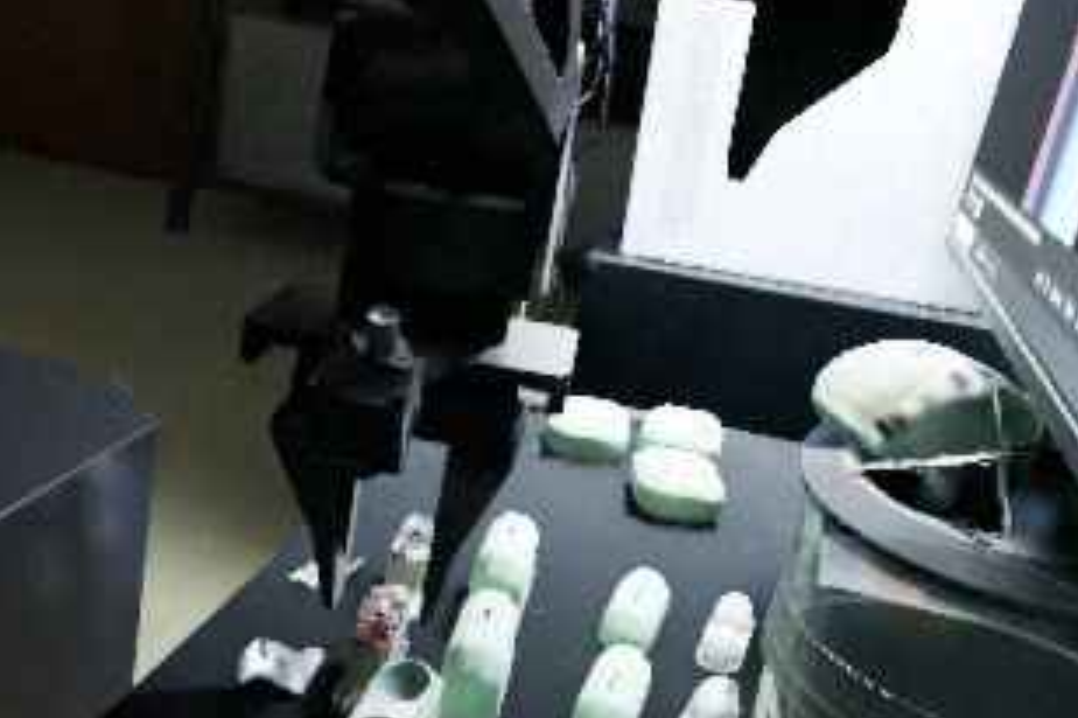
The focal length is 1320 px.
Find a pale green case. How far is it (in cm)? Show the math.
Position in the image: (659, 474)
Edges: (634, 485), (720, 485)
Size in pixels = 720 - 634 = 86 px
Actual size ≈ 4.2 cm
Distance = focal length * actual size / size in pixels = 1320 * 4.2 / 86 = 64.5 cm
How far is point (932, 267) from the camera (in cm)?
81.5
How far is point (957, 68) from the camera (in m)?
0.792
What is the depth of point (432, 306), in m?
0.402
